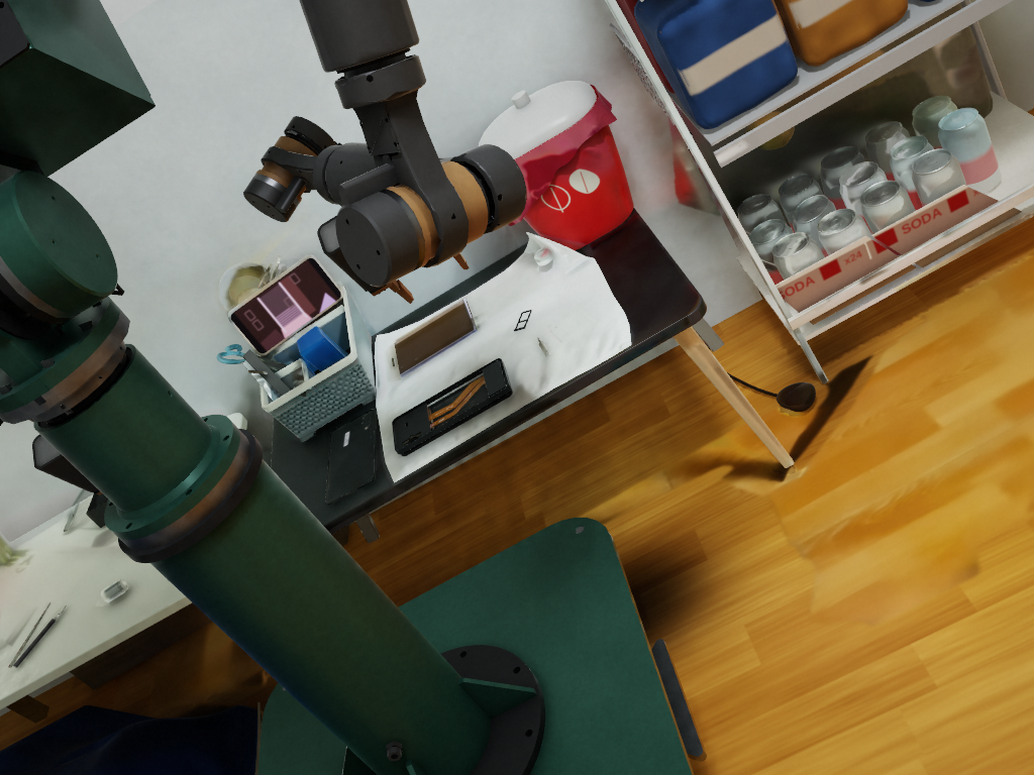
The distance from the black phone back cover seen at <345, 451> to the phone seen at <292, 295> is 31 cm.
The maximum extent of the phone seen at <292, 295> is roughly 17 cm.
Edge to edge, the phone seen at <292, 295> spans 9 cm.
